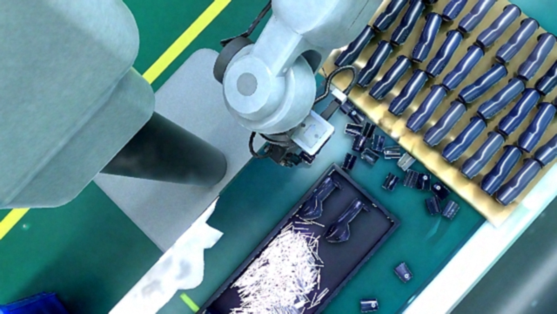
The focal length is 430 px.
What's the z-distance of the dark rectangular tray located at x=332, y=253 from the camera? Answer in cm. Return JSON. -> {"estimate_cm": 73.8}
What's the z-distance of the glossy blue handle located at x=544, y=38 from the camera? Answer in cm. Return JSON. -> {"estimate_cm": 71.7}
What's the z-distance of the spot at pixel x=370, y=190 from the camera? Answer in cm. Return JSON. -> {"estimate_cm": 74.7}
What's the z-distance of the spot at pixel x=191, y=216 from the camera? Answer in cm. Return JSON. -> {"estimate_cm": 130.5}
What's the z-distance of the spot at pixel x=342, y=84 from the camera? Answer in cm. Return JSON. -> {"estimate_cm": 76.7}
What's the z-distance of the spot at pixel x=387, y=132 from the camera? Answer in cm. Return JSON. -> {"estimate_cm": 75.2}
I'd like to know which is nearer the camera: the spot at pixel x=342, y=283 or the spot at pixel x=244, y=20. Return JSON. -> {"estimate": "spot at pixel x=342, y=283"}
